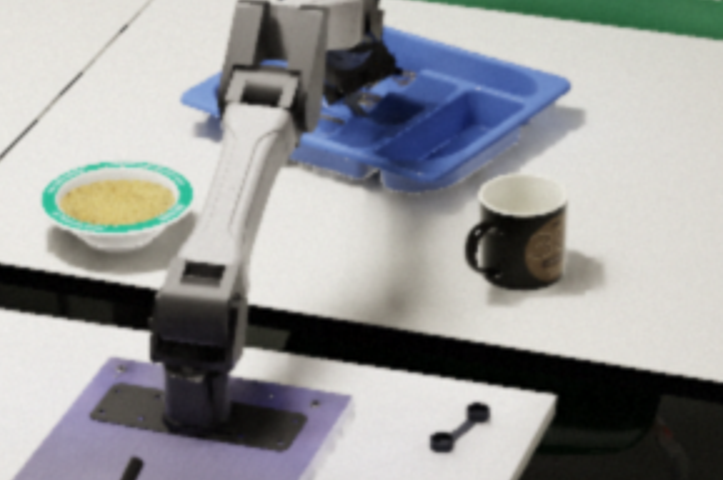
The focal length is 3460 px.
In this picture, how far from the camera is the green-rimmed bowl? No need to be exact.

3.7 metres

Is the green-rimmed bowl small enough across to fit a 0.1 metres opening?

Nope

Work out how far the green-rimmed bowl at (91, 173) is from the black mug at (526, 208). No need to be exact.

0.5 metres

Depth to the black mug, please. No need to be exact.

3.6 metres

